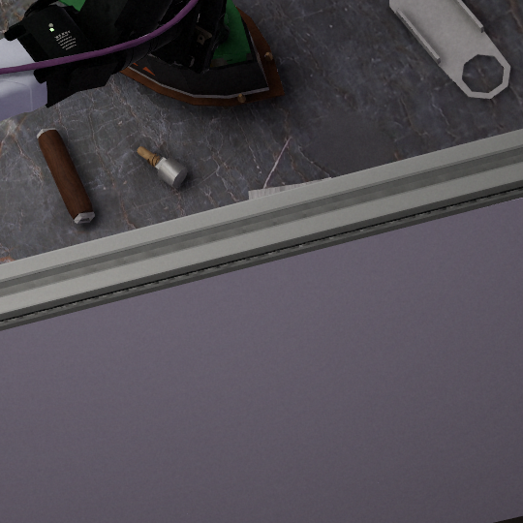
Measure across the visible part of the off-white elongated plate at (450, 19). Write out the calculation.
True size ≈ 6.7 cm
Edge pixels: (428, 53), (474, 14)
Size in the image = √((474 − 428)² + (53 − 14)²) = 60 px
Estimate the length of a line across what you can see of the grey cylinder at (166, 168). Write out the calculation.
True size ≈ 6.3 cm
Edge pixels: (138, 148), (182, 180)
Size in the image = √((182 − 138)² + (180 − 148)²) = 54 px
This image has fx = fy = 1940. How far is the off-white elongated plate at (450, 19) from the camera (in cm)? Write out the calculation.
Depth = focal length × true size ÷ size in the image = 1940 × 6.7 ÷ 60 = 216.6 cm
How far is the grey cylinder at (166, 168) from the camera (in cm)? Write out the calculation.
Depth = focal length × true size ÷ size in the image = 1940 × 6.3 ÷ 54 = 226.3 cm
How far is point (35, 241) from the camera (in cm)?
219.1
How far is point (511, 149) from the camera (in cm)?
107.3
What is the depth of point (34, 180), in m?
2.22
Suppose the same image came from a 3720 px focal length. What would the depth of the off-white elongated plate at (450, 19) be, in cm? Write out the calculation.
Depth = focal length × true size ÷ size in the image = 3720 × 6.7 ÷ 60 = 415.4 cm
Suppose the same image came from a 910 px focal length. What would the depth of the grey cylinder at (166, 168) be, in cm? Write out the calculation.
Depth = focal length × true size ÷ size in the image = 910 × 6.3 ÷ 54 = 106.2 cm
